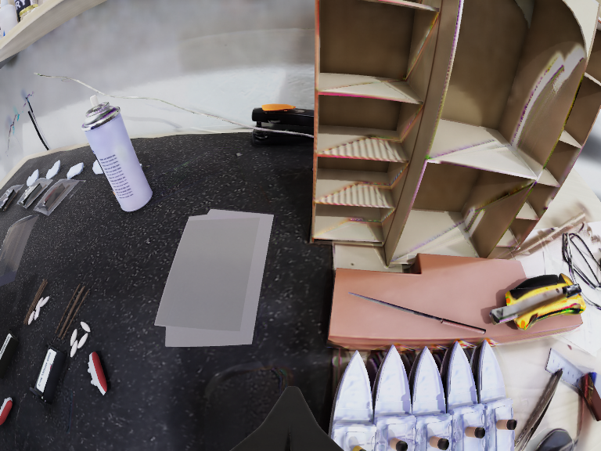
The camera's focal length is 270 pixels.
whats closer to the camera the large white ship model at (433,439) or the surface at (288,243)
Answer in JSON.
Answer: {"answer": "large white ship model at (433,439)"}
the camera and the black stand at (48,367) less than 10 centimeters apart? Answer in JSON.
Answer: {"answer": false}
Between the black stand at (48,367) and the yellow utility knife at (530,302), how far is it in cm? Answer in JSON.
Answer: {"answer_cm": 49.7}
